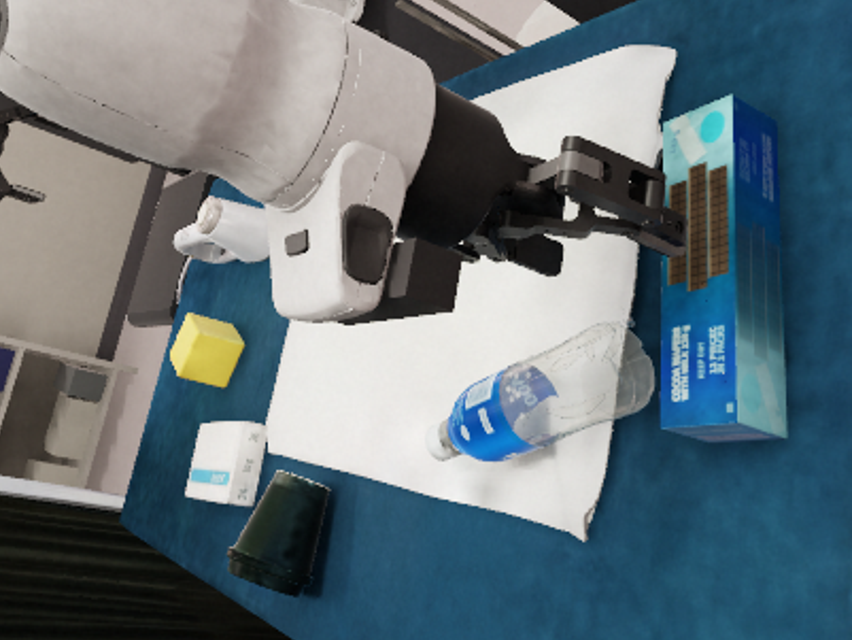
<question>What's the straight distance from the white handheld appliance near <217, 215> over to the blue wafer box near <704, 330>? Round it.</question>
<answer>approximately 78 centimeters</answer>
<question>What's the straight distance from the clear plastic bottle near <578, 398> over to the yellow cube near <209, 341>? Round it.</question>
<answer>approximately 70 centimeters</answer>
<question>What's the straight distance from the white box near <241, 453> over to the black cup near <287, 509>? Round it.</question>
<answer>approximately 20 centimeters</answer>
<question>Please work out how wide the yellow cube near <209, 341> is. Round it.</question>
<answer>approximately 9 centimeters</answer>
